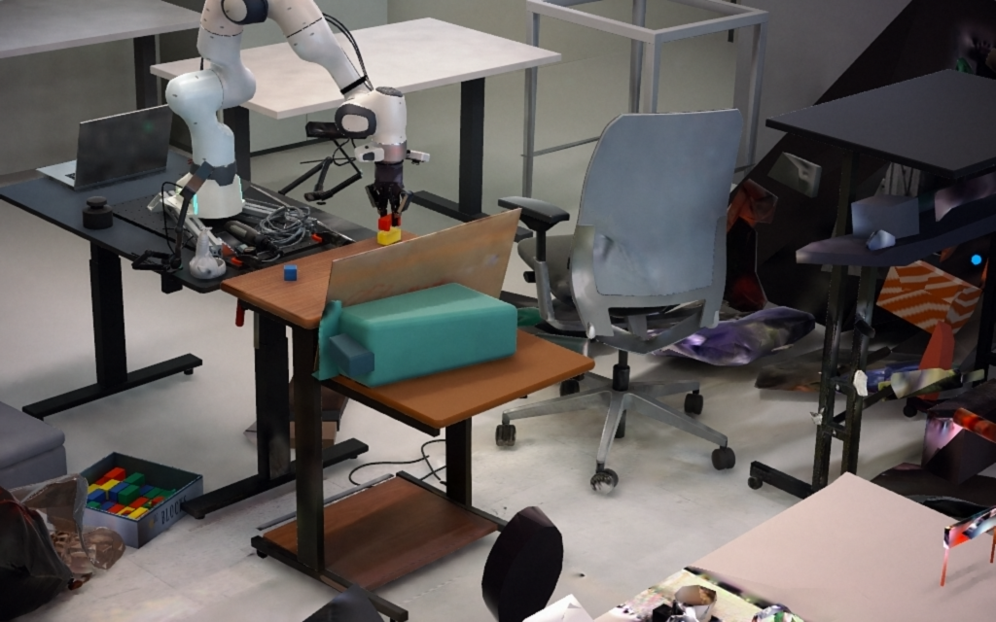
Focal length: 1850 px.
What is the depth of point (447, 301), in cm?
439.6
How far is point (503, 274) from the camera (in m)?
4.688
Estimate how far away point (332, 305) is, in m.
4.246
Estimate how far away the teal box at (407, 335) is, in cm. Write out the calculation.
Real span ≈ 48.2 cm
Edges: (319, 349), (517, 319)
Span in the image = √((517 - 319)² + (349 - 319)²) = 200 px
Distance from the camera = focal length · real span / span in the image = 1850 · 48.2 / 200 = 445.9 cm
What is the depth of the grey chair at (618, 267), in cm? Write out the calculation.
Real span ≈ 105.4 cm
Edges: (616, 485), (621, 113)
Span in the image = √((621 - 616)² + (485 - 113)²) = 372 px
Distance from the camera = focal length · real span / span in the image = 1850 · 105.4 / 372 = 524.2 cm
